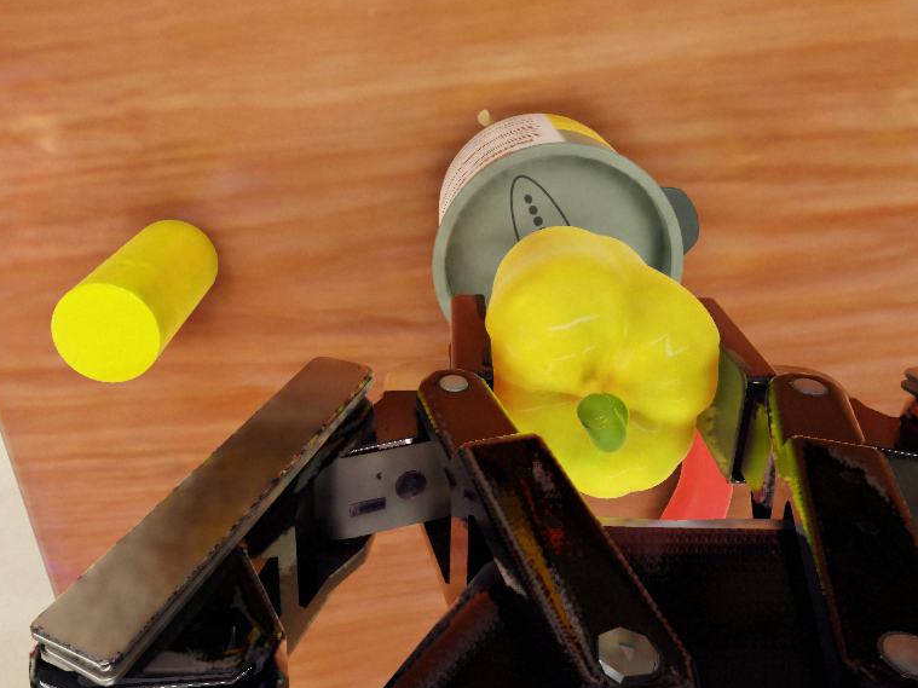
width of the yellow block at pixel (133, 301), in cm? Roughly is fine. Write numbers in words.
three centimetres
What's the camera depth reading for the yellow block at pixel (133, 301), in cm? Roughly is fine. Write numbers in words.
twenty-one centimetres
